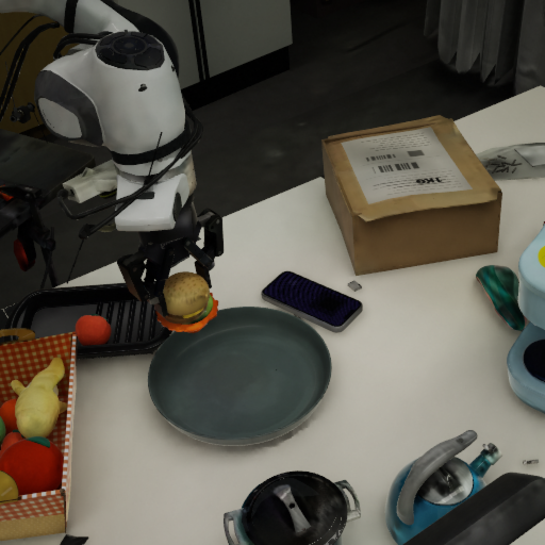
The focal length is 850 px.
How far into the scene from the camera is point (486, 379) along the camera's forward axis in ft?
3.77

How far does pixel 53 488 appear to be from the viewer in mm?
1014

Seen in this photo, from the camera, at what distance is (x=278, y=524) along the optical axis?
894mm

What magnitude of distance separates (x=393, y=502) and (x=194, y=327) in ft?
1.07

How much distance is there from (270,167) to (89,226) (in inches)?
84.86

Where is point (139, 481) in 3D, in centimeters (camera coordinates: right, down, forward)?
(-16.6, 26.2, 106.0)

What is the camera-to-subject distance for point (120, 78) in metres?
0.84

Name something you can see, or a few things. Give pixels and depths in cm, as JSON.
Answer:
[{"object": "grey plate", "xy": [256, 398], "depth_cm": 114.6}, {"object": "toy burger", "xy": [183, 315], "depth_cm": 106.1}, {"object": "yellow plush toy", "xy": [37, 419], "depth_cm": 104.0}, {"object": "brown cardboard box", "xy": [409, 187], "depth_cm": 130.2}, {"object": "phone", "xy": [300, 299], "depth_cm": 128.7}]

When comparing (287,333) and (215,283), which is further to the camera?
(215,283)

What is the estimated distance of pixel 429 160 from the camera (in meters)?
1.38

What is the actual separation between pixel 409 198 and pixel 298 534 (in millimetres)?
579

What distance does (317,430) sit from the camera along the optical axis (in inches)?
43.43

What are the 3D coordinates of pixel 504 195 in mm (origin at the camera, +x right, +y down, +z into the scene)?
(405, -135, 1481)

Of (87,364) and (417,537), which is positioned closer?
(417,537)

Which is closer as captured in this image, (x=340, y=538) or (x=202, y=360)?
(x=340, y=538)

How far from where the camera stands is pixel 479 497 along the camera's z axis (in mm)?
534

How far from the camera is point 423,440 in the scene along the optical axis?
1.08 meters

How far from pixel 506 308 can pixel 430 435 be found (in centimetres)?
24.1
